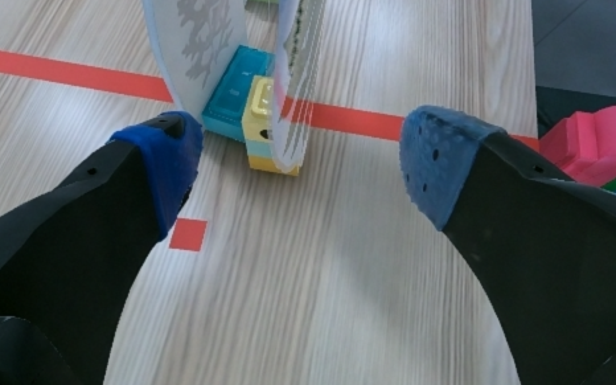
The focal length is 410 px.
The surface at 50,105 is how far from the camera? Round it.
I'd estimate 28cm.
distance from the surface at 115,286 to the surface at 50,105? Round it.
Approximately 26cm.
How far into the scene is the surface at 405,158, counting from the camera? Round it.
Approximately 12cm.
Camera distance of the surface at 110,76? Round it.
Close to 30cm.
Tell me if the surface at 50,95 is nearer to the camera than 50cm.
Yep
At what distance from the camera does the surface at 115,286 appear? Round it.
The camera is 8cm from the surface at 115,286.
